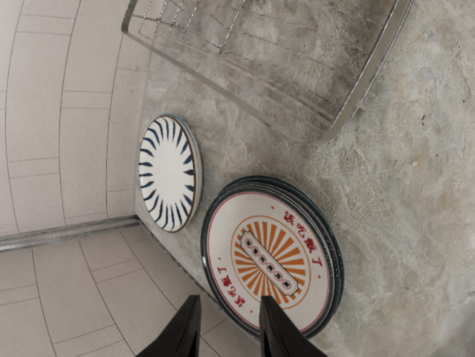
Depth aside, aligning with the dish rack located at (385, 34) needs a move of 8 centimeters right and 12 centimeters up.
Ignoring sideways offset, the white plate located at (254, 233) is ahead of the fingertips along the tool axis by 15 centimeters.
The distance separating the surface at (473, 245) from the fingertips is 21 centimeters.
From the hand's current position, the surface at (185, 198) is to the left.
Projected onto the approach axis, the distance from the fingertips to the dish rack comes to 4 centimeters.
Straight-line range from the fingertips to the surface at (463, 258): 21 centimeters.
Measured along the approach axis, the fingertips are short of the surface at (185, 198) by 26 centimeters.
